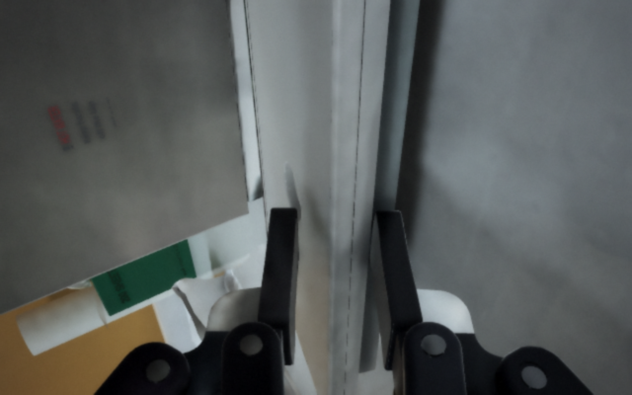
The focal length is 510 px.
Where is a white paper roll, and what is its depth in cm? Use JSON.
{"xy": [54, 316], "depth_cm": 66.9}
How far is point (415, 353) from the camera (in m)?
0.104
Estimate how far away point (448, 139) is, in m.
0.149
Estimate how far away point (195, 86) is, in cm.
22.6
